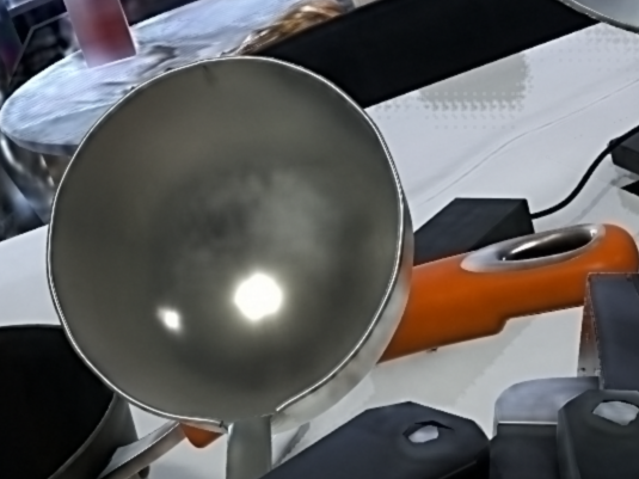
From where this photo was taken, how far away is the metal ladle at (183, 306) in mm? Roughly 274 millimetres.
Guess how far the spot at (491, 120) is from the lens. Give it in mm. Roughly 926 millimetres.
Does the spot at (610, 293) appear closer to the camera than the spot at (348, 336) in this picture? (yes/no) Yes.
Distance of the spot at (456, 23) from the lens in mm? Roughly 1267 millimetres.
